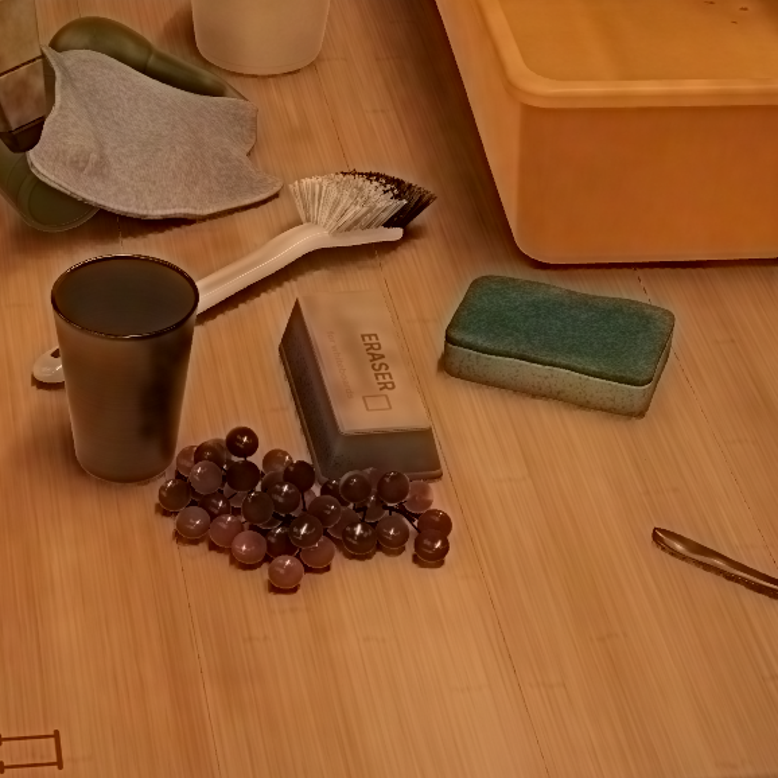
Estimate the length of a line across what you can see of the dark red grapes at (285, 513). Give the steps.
Actual size ≈ 14.2 cm
Edge pixels: (169, 480), (441, 559)
Apparent size = √((441 - 169)² + (559 - 480)²) = 283 px
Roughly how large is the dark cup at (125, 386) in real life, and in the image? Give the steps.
Actual size ≈ 11.6 cm
Edge pixels: (125, 254), (125, 482)
Apparent size = 482 - 254 = 228 px
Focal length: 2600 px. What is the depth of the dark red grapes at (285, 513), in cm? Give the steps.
Depth = focal length · actual size / apparent size = 2600 · 14.2 / 283 = 130.5 cm
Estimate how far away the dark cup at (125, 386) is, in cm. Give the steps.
Depth = focal length · actual size / apparent size = 2600 · 11.6 / 228 = 132.3 cm
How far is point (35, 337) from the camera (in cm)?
142.8
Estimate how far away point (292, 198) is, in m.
1.555
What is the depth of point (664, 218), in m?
1.481
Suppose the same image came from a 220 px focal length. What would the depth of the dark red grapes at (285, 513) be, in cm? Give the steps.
Depth = focal length · actual size / apparent size = 220 · 14.2 / 283 = 11.0 cm
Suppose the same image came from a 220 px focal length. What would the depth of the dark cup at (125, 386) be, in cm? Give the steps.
Depth = focal length · actual size / apparent size = 220 · 11.6 / 228 = 11.2 cm
